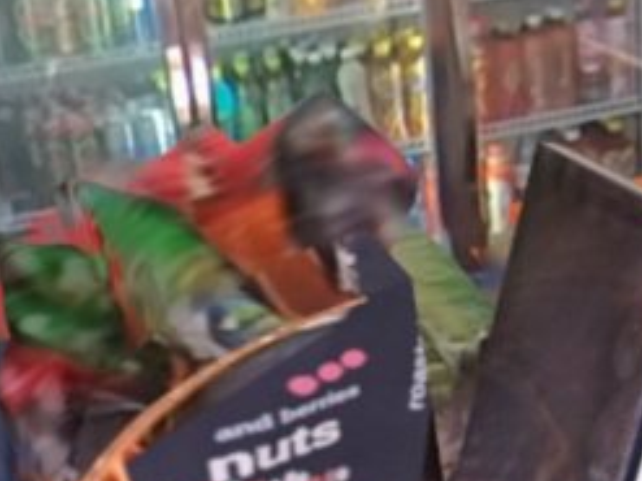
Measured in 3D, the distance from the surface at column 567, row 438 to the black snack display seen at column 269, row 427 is 27.5 cm.
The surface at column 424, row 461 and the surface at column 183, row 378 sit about 18.9 cm from each other.
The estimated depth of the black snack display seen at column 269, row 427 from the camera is 75.4 cm.
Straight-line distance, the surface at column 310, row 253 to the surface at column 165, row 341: 13.6 cm.
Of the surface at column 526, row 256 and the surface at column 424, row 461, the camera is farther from the surface at column 424, row 461.
